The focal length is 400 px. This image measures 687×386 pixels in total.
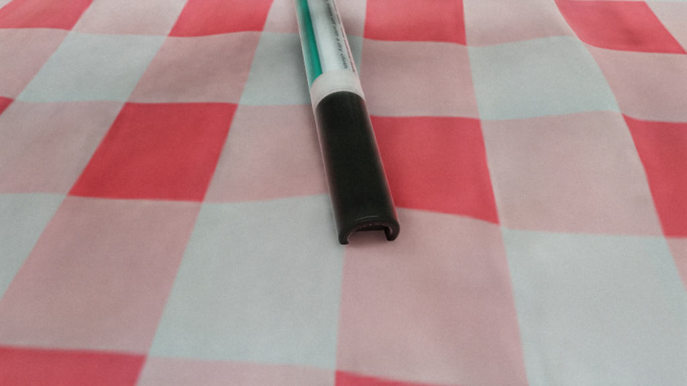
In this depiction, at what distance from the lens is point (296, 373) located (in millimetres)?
79

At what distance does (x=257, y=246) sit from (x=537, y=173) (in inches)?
3.18

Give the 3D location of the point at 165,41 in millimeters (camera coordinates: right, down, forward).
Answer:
(-72, -62, 161)

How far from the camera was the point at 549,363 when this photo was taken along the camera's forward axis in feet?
0.28

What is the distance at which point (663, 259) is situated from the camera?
0.319ft

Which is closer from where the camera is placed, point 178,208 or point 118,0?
point 178,208

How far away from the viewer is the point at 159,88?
14.2cm

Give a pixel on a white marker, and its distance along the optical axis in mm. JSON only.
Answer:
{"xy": [331, 39], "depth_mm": 128}

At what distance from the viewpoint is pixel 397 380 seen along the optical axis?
7.8 centimetres

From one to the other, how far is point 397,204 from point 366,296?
0.087 feet

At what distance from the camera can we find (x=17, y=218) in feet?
0.36

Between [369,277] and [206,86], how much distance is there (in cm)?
9.4

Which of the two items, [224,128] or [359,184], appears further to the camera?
[224,128]

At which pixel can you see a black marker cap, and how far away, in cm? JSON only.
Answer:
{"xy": [349, 151], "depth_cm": 9.9}

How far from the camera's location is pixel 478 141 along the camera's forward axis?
0.12 metres

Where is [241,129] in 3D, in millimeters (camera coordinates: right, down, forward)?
(-33, -20, 128)

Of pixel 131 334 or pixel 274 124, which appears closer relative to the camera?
pixel 131 334

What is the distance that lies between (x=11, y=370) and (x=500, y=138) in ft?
0.45

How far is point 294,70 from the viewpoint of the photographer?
0.14 meters
